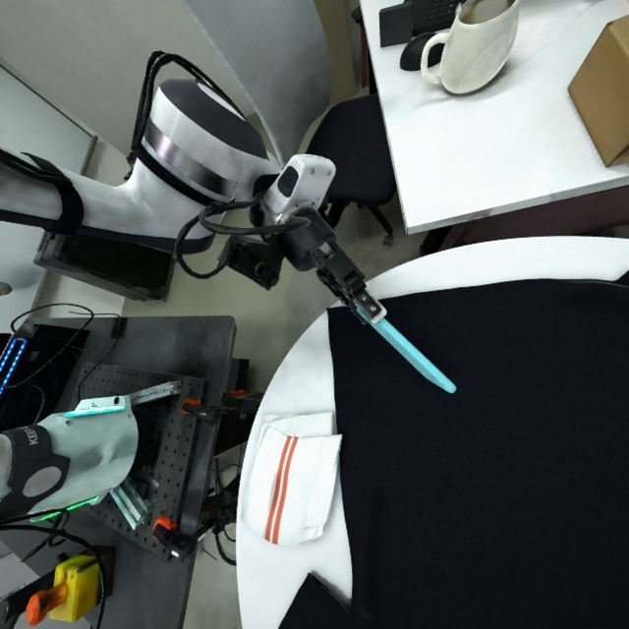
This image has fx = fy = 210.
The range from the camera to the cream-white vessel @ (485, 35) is 357 mm.
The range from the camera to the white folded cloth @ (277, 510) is 335 mm.
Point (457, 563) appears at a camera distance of 270 mm.
